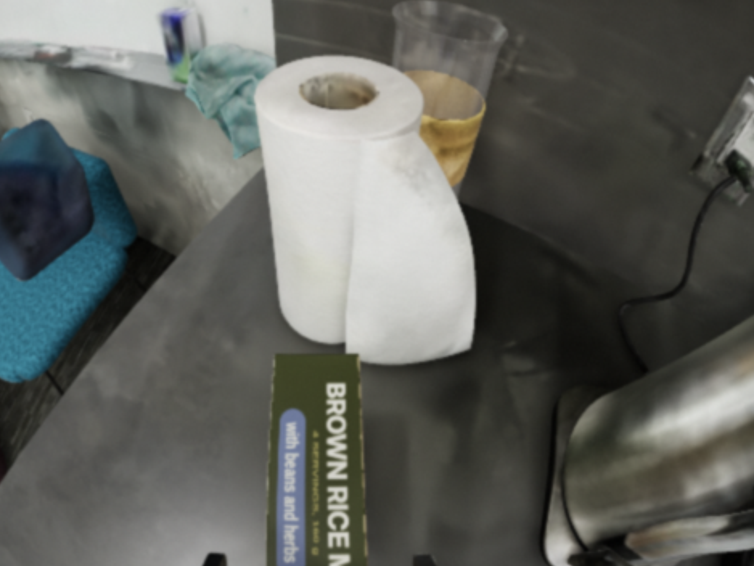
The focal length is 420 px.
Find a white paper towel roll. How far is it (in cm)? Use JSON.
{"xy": [327, 132], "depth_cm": 18.1}
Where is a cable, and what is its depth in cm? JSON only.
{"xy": [624, 335], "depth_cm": 34.1}
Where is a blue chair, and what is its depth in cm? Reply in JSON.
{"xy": [37, 232], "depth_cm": 61.7}
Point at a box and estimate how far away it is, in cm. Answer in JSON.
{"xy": [330, 486], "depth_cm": 12.7}
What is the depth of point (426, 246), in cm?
23.3
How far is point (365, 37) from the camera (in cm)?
35.1
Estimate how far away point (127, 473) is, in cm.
27.9
